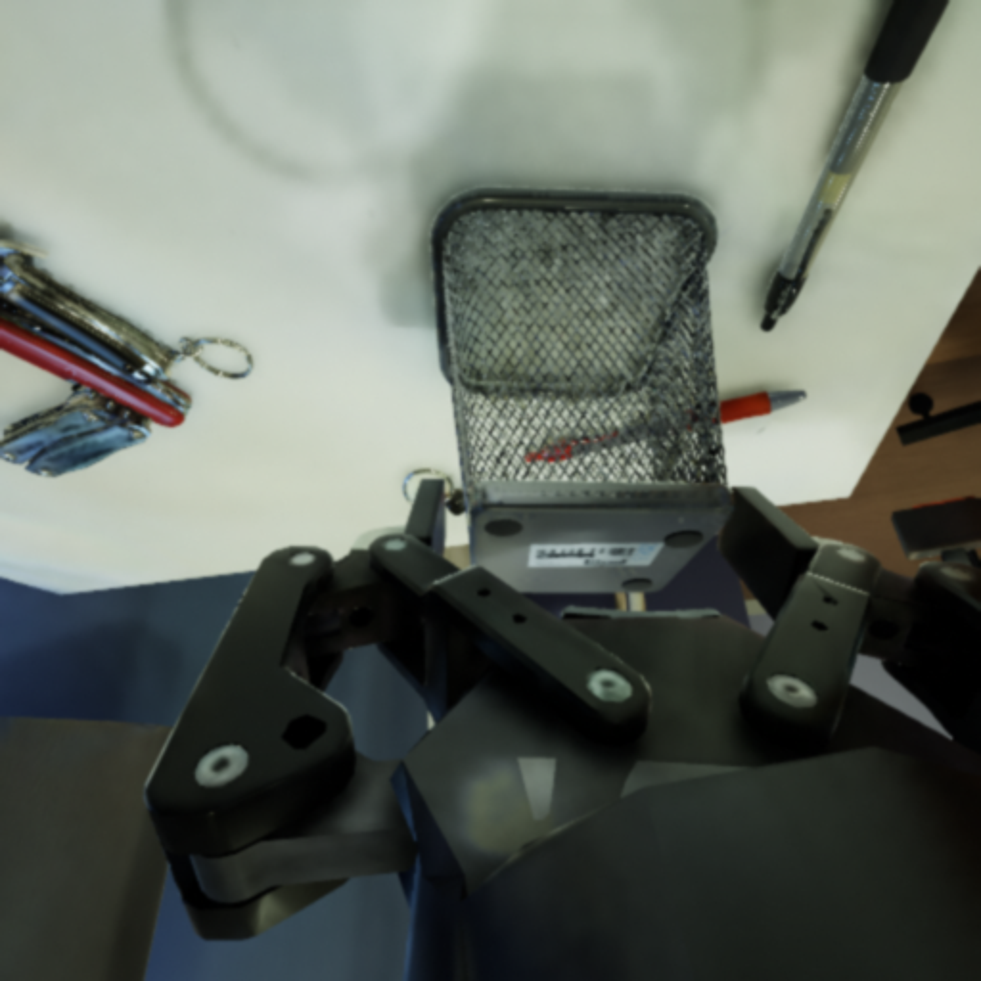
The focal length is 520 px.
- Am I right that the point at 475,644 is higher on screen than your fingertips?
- No.
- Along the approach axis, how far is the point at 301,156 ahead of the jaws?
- Along the tool axis, the point at 301,156 sits beyond the tool tip by 3.3 cm.
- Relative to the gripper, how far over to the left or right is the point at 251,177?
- The sideways correction needed to align the end effector with the point at 251,177 is 10.5 cm to the left.
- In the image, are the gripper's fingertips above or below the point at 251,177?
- In the image, the gripper's fingertips are below the point at 251,177.
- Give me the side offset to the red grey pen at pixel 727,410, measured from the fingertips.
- The sideways correction needed to align the end effector with the red grey pen at pixel 727,410 is 8.8 cm to the right.
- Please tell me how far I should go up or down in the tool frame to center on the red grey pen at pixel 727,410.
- In the wrist camera image, the vertical offset of the red grey pen at pixel 727,410 from the gripper's pointing line is 0.3 cm up.
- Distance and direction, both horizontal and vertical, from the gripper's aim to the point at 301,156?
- Depth aside, aligning with the point at 301,156 needs a move of 8.7 cm to the left and 10.0 cm up.
